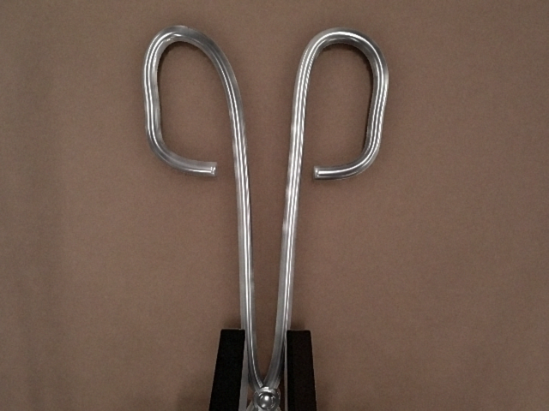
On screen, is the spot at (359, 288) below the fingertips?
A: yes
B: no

B: no

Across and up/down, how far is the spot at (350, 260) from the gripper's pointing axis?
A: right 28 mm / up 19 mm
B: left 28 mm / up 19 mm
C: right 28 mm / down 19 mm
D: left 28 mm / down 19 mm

A: right 28 mm / up 19 mm

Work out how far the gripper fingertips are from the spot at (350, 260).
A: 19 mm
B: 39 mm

B: 39 mm

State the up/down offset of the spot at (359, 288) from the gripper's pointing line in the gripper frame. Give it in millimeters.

Up 12 mm

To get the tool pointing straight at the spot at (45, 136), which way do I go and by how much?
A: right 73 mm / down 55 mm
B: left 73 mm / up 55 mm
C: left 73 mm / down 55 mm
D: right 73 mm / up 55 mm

B: left 73 mm / up 55 mm

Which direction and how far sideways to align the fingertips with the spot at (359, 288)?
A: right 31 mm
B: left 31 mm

A: right 31 mm

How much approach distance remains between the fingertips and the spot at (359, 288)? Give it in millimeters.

15 mm

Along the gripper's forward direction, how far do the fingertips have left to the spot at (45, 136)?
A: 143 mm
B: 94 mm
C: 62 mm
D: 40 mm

D: 40 mm

